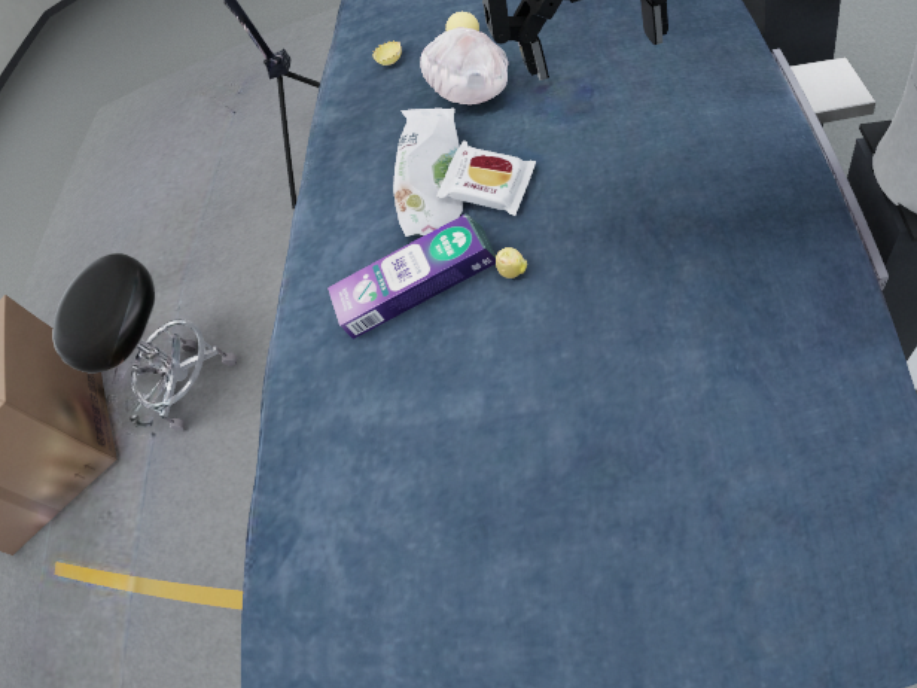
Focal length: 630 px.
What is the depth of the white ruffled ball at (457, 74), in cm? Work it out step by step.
Actual size ≈ 9.8 cm
Edges: (439, 93), (490, 41)
Apparent size = √((490 − 439)² + (93 − 41)²) = 73 px
Distance from the camera = focal length × actual size ÷ apparent size = 630 × 9.8 ÷ 73 = 84.6 cm
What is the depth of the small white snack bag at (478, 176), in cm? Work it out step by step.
Actual size ≈ 9.9 cm
Edges: (448, 168), (525, 190)
Apparent size = √((525 − 448)² + (190 − 168)²) = 80 px
Distance from the camera = focal length × actual size ÷ apparent size = 630 × 9.9 ÷ 80 = 78.0 cm
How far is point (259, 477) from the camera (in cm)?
63.8
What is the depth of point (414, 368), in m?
0.659
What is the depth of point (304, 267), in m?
0.781
